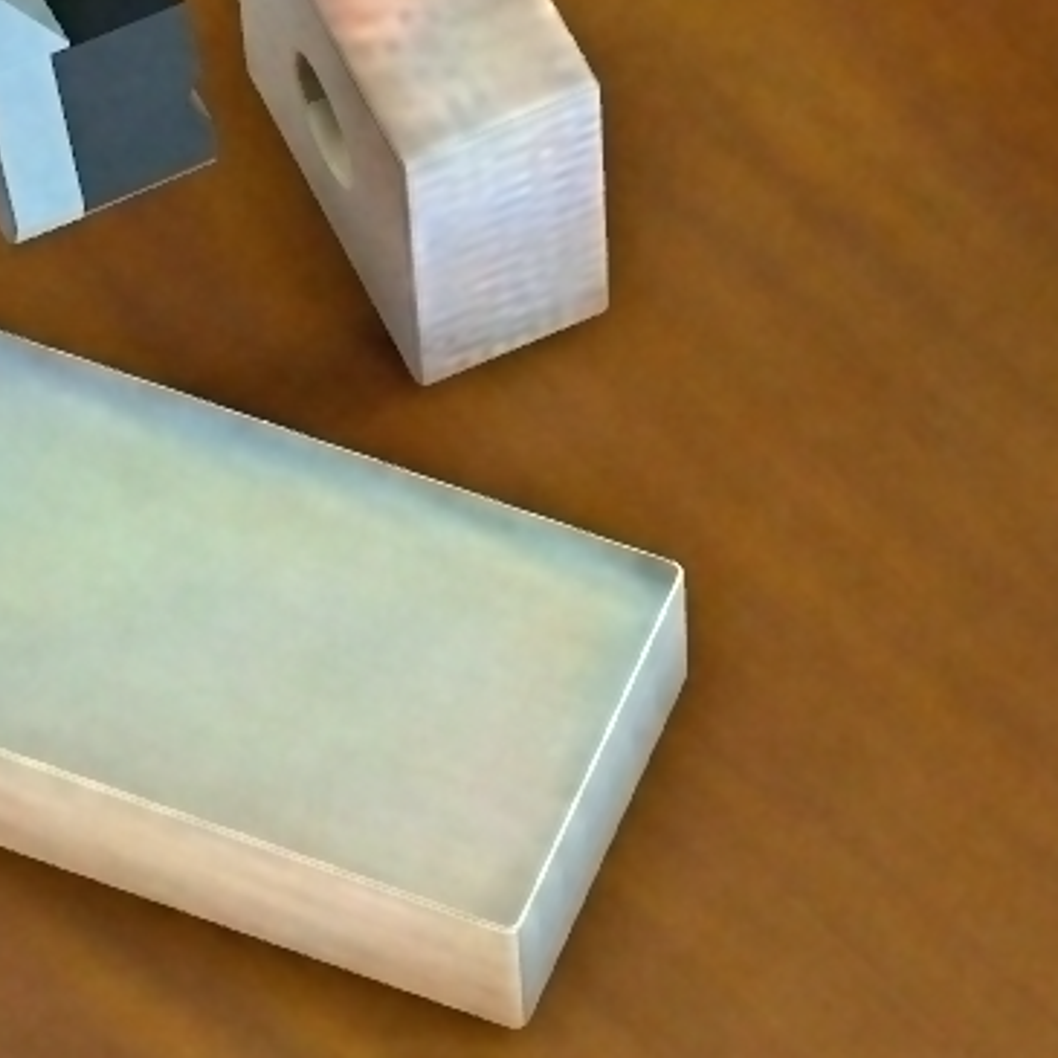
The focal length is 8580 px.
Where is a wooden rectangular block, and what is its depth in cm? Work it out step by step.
Position in the image: (453, 717)
Endpoints: (96, 881), (260, 420)
Apparent span = √((260 − 96)² + (881 − 420)²) = 489 px
Real span ≈ 3.2 cm
Distance = focal length × real span ÷ apparent span = 8580 × 3.2 ÷ 489 = 56.1 cm
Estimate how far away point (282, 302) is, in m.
0.589
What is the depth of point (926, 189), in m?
0.594
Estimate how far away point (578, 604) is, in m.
0.560
